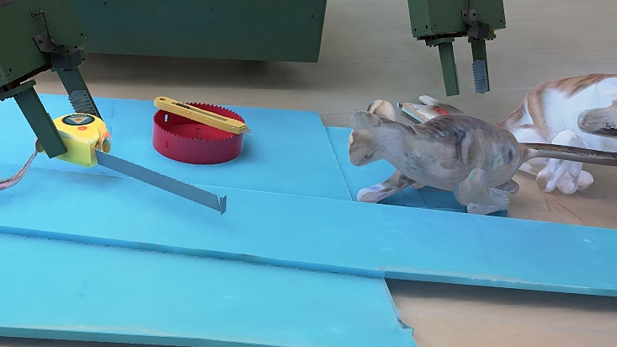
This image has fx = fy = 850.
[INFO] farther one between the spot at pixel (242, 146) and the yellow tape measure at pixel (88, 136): spot at pixel (242, 146)
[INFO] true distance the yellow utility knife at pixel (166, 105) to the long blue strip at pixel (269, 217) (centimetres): 24.7
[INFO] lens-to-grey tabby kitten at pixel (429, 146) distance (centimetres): 99.9
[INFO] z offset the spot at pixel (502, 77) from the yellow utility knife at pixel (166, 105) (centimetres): 48.3
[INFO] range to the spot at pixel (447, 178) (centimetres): 101.1
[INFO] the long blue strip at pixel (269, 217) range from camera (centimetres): 94.1
